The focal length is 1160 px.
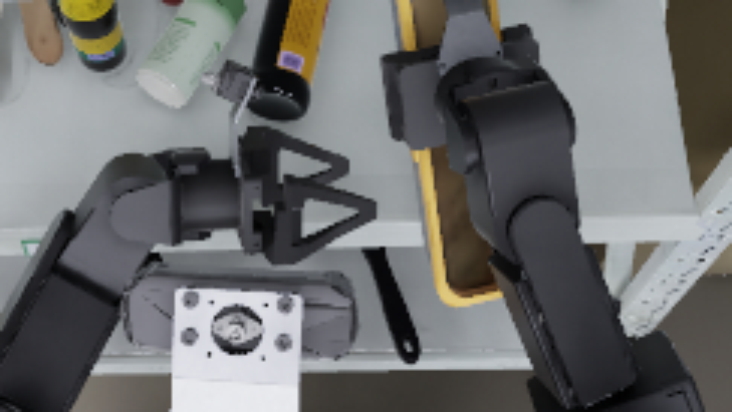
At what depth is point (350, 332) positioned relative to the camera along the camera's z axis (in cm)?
45.7

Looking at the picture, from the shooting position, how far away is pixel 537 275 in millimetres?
761

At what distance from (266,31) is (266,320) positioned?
2.119ft

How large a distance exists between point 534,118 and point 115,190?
12.43 inches

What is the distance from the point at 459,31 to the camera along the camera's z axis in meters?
0.823

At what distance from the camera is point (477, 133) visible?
747 millimetres

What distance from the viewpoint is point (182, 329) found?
451 millimetres

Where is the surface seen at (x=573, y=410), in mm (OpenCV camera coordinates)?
(140, 139, 803)

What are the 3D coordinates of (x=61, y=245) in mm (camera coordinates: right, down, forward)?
(-233, 30, 872)

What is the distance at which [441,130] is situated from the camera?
0.854m

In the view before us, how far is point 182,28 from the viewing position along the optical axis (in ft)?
3.482

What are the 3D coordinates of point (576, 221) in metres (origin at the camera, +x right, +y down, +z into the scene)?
(0.135, 0.010, 0.770)

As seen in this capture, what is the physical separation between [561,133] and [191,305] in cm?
37.1

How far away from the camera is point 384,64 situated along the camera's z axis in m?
0.849

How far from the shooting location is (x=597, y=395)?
79.1 centimetres

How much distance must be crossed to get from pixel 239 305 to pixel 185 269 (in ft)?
0.103
